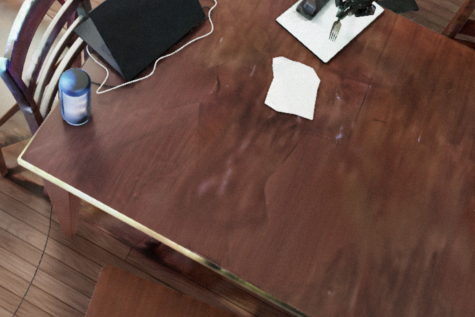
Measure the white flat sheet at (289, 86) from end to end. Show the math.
Real size ≈ 13.3 cm
Edges: (271, 83), (316, 91)
Size in pixels = √((316 - 271)² + (91 - 83)²) = 46 px
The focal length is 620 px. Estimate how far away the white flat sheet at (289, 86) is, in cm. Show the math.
Distance from the camera = focal length · real size / size in pixels = 620 · 13.3 / 46 = 179.3 cm
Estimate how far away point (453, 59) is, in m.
1.89
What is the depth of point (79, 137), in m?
1.64
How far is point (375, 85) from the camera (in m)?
1.81
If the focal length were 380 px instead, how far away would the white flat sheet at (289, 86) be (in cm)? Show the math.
Distance from the camera = focal length · real size / size in pixels = 380 · 13.3 / 46 = 109.9 cm
